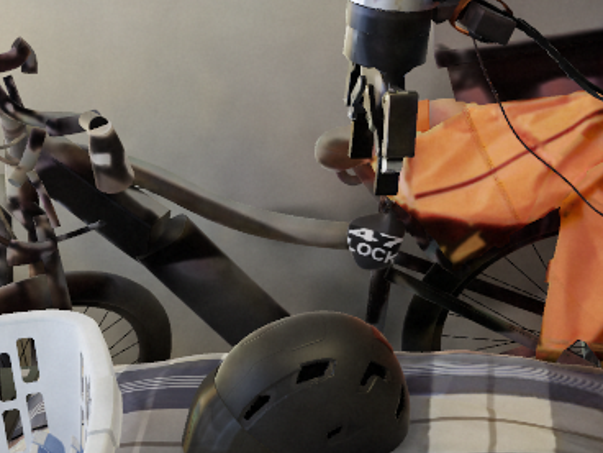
From the lens, the black helmet at (267, 391) is about 1.81 metres away.
From the lens, the bike at (110, 189) is about 2.20 metres away.
From the lens, the point at (294, 391) is about 1.81 metres away.
From the lens, the point at (566, 337) is about 2.33 metres away.
From the lens, the point at (12, 437) is about 2.08 metres away.
From the lens, the point at (54, 197) is about 2.66 metres away.
